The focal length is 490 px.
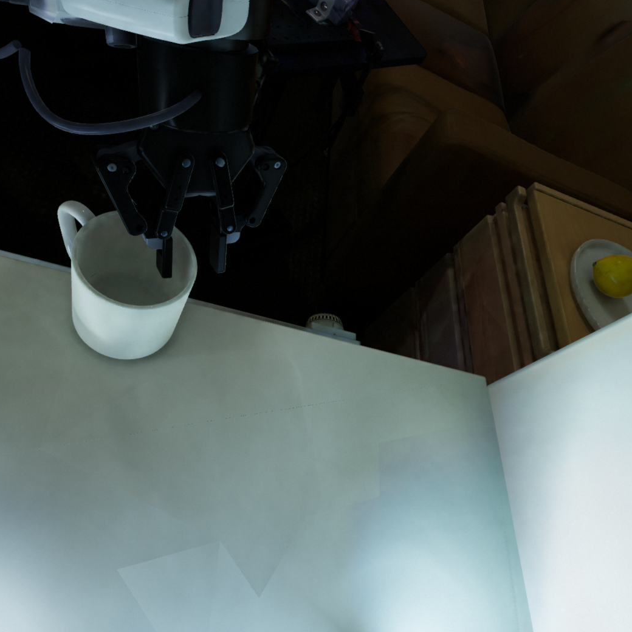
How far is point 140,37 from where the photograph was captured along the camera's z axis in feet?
0.994

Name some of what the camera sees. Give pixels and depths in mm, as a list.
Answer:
- yellow fruit (625, 273): 821 mm
- drawer (440, 319): 1108 mm

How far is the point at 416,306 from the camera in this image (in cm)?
124.9

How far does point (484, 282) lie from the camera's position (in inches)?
39.14

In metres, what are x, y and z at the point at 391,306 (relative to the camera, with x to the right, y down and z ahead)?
(0.209, -0.026, 1.351)

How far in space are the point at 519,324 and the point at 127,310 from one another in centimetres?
71.6

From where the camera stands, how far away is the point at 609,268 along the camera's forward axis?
83.2 cm

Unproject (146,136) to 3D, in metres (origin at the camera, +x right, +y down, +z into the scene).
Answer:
(-0.111, -0.117, 0.324)

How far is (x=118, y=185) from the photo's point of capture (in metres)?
0.329

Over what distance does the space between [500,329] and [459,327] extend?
145mm

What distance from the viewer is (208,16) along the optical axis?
10.01 inches

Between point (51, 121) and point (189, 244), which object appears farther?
point (189, 244)

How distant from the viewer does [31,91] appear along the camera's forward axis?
0.254 metres

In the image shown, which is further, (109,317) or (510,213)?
(510,213)

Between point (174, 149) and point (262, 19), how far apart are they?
9.9 cm

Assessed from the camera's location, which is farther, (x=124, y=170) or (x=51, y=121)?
(x=124, y=170)

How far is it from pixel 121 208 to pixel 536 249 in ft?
2.653

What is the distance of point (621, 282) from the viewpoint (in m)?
0.825
